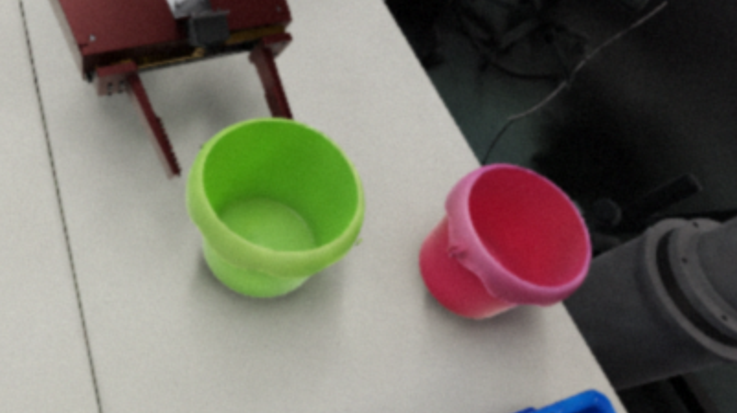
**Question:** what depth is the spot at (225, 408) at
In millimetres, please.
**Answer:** The spot at (225, 408) lies at roughly 301 millimetres from the camera.

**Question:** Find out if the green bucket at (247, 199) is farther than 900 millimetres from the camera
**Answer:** no

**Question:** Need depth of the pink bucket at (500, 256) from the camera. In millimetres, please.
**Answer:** The pink bucket at (500, 256) sits 453 millimetres from the camera.

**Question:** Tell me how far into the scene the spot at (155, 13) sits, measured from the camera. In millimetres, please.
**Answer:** The distance from the camera to the spot at (155, 13) is 315 millimetres.

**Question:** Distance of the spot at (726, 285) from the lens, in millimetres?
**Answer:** Seen from the camera, the spot at (726, 285) lies at a depth of 455 millimetres.

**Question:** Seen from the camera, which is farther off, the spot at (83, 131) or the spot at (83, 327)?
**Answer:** Checking the spot at (83, 131) against the spot at (83, 327), the farther from the camera turns out to be the spot at (83, 131).

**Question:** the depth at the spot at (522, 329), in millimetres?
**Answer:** Seen from the camera, the spot at (522, 329) lies at a depth of 425 millimetres.

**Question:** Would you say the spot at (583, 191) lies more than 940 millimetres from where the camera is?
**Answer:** yes

